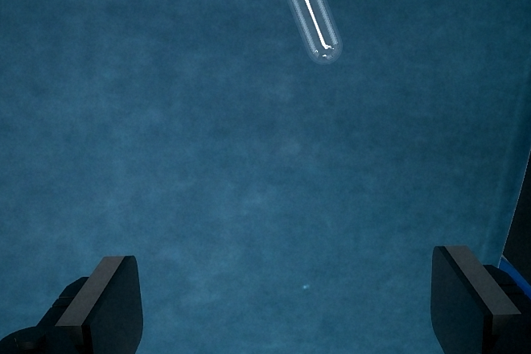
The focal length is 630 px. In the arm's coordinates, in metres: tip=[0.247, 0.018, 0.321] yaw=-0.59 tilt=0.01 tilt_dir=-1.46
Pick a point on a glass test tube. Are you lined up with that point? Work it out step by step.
Glass test tube: pixel (320, 43)
Spot straight below the gripper: (278, 119)
Gap right in the picture ~ 0.023 m
Gap up in the picture ~ 0.042 m
Picture right, in the arm's axes = (cos(yaw), sin(yaw)) = (cos(-0.59), sin(-0.59)) = (0.831, -0.556)
Picture up, in the arm's axes = (-sin(yaw), cos(yaw)) = (0.556, 0.831)
Move = gap right * picture right + gap up * picture up = 0.023 * (0.831, -0.556) + 0.042 * (0.556, 0.831) = (0.042, 0.022) m
Goal = tip + move = (0.247, 0.018) + (0.042, 0.022) = (0.289, 0.040) m
Distance to move = sqrt(0.042**2 + 0.022**2) = 0.047 m
Lined up (within 0.02 m)? 0.047 >= 0.02, so no
